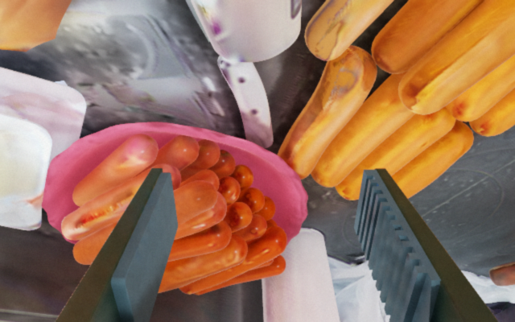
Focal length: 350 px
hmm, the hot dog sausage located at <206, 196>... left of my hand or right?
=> left
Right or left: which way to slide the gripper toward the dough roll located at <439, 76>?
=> right
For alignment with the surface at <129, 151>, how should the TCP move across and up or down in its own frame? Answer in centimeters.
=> 9 centimeters left, 4 centimeters down
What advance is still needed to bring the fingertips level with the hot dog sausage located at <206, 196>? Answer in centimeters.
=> roughly 9 centimeters
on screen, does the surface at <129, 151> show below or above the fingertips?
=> above
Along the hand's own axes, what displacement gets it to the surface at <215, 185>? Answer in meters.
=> 0.04 meters left, 0.08 meters down, 0.13 meters forward
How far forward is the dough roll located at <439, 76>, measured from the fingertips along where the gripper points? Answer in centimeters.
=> roughly 9 centimeters
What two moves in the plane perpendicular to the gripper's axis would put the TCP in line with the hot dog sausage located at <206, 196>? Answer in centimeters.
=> 4 centimeters left, 6 centimeters down
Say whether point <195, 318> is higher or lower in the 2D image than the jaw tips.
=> lower
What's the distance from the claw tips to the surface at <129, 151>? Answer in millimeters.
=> roughly 142 millimeters
